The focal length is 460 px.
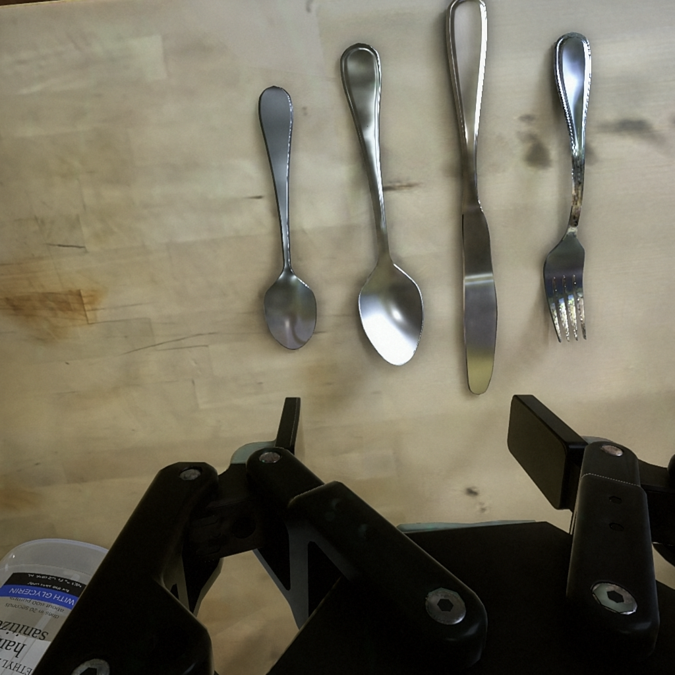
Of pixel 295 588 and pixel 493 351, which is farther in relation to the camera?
pixel 493 351

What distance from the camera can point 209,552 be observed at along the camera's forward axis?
107mm

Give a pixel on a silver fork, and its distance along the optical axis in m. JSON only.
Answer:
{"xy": [569, 71], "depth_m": 0.272}

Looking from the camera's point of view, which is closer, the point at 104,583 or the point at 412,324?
the point at 104,583

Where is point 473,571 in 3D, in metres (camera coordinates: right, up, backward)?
(0.024, -0.042, -0.082)

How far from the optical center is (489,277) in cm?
30.7

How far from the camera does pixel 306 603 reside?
9.5cm

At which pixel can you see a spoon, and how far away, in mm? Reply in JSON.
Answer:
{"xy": [388, 287], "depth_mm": 305}

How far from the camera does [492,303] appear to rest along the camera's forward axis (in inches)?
12.27

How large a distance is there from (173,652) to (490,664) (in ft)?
0.153

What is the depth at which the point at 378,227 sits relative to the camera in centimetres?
28.6

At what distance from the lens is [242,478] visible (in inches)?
4.49

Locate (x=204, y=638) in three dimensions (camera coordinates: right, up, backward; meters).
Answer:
(-0.019, -0.044, -0.067)

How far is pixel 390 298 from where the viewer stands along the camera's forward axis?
0.306 metres

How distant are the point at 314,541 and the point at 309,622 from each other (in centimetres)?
1.6

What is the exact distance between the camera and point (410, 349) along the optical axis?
0.981 ft

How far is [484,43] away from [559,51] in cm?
4.6

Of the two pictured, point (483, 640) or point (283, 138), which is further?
point (283, 138)

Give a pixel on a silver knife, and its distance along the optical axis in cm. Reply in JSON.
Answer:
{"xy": [478, 338], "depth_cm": 31.8}

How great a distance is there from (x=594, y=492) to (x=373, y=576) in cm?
5.1
